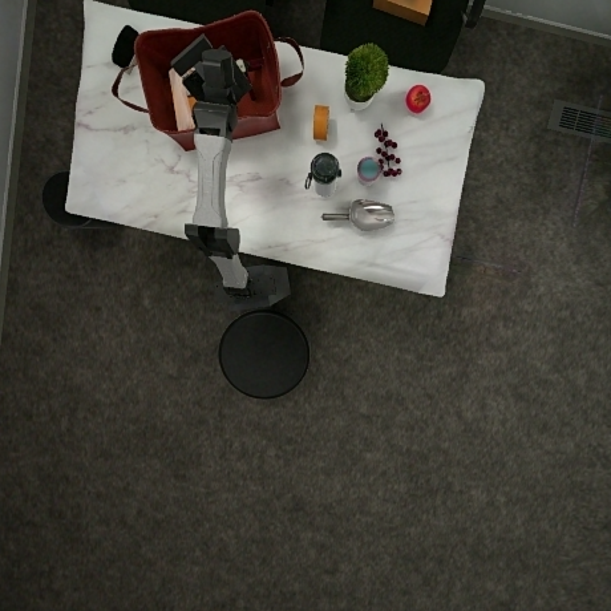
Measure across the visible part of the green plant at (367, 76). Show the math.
Real size ≈ 10.8 cm
Opposite edges: (347, 76), (387, 76)
Size in the image = 387 − 347 = 40 px
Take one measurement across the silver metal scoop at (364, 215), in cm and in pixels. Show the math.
Real size ≈ 24.1 cm
Opposite edges: (321, 215), (394, 215)
Size in the image = 394 − 321 = 73 px
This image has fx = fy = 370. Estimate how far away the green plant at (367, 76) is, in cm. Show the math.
Depth = focal length × real size / size in the image = 370 × 10.8 / 40 = 99.9 cm
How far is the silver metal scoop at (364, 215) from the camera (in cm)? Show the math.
Depth = focal length × real size / size in the image = 370 × 24.1 / 73 = 122.2 cm
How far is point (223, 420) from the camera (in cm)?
205.2
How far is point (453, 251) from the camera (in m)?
1.952
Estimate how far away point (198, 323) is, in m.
1.983
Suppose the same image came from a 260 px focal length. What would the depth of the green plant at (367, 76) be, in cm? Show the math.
Depth = focal length × real size / size in the image = 260 × 10.8 / 40 = 70.2 cm
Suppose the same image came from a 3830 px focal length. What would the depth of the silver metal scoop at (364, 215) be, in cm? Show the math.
Depth = focal length × real size / size in the image = 3830 × 24.1 / 73 = 1264.4 cm
